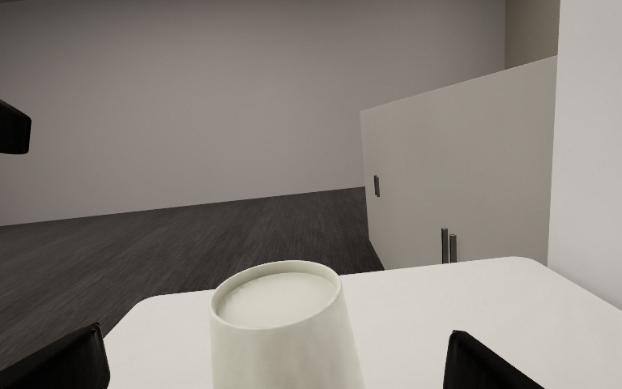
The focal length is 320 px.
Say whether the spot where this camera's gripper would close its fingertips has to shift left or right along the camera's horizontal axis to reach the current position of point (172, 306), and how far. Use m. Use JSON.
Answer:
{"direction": "left", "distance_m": 0.193}

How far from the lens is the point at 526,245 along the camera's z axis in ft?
2.05

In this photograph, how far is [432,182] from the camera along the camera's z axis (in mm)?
1092

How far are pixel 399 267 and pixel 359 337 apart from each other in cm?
142.1

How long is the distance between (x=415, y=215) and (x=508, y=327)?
1.00 m

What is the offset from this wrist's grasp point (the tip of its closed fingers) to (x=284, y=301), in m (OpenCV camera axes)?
(0.000, -0.007, 0.035)

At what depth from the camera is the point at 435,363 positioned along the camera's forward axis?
310mm

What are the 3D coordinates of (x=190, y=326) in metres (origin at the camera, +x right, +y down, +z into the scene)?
(-0.156, 0.171, 0.417)

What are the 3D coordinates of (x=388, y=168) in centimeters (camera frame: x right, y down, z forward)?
(41.3, -13.6, 171.4)

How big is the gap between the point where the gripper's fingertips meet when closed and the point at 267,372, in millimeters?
14

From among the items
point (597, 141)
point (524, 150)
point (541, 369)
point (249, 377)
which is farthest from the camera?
point (524, 150)

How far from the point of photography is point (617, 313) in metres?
0.35

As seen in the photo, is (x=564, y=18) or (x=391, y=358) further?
(x=564, y=18)

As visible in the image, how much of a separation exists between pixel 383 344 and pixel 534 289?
0.731ft

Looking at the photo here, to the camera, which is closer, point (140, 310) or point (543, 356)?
point (543, 356)

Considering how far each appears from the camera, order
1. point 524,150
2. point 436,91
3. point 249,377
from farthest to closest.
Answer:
point 436,91
point 524,150
point 249,377

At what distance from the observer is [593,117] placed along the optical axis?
38.4cm

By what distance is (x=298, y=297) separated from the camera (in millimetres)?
130

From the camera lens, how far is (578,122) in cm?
40.5

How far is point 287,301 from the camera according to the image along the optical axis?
0.13 m

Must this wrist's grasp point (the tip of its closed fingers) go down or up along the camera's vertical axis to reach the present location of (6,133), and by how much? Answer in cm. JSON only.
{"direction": "up", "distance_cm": 8.2}

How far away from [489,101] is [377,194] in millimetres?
1335

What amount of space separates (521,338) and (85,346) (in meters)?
0.38

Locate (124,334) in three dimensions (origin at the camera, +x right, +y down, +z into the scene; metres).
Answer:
(-0.241, 0.181, 0.415)

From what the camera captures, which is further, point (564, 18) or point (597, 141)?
point (564, 18)

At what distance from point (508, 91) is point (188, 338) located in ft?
2.28

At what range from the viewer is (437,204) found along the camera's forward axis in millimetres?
1062
